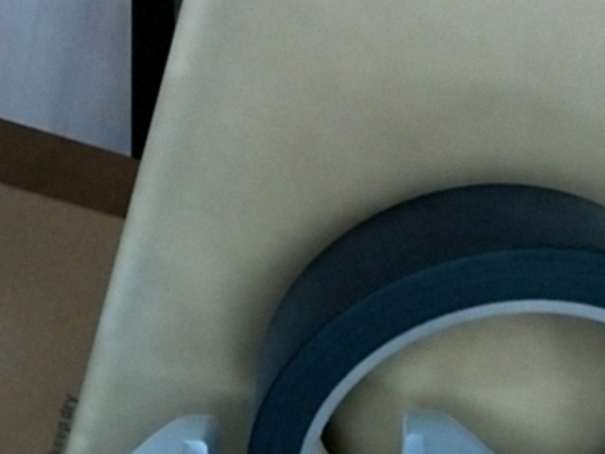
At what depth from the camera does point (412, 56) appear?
3.31 inches

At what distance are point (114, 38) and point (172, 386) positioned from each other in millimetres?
802

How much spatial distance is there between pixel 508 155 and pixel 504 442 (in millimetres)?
45

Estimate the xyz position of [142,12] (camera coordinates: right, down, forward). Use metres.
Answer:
(-0.159, -0.213, 0.743)

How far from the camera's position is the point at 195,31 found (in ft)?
0.28

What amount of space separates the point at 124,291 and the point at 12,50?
33.15 inches

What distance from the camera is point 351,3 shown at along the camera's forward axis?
82 millimetres

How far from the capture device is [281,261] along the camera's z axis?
3.73 inches

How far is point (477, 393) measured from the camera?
0.335 feet

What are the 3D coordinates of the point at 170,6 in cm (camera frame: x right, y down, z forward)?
(-13.2, -22.1, 74.6)

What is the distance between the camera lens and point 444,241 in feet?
0.25

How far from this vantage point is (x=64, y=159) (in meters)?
0.37

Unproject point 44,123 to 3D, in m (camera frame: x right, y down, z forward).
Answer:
(-0.307, -0.122, 0.885)

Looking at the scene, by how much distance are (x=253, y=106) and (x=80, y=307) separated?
28.2 centimetres

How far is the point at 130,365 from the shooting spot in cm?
10.2

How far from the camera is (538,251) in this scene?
0.07m
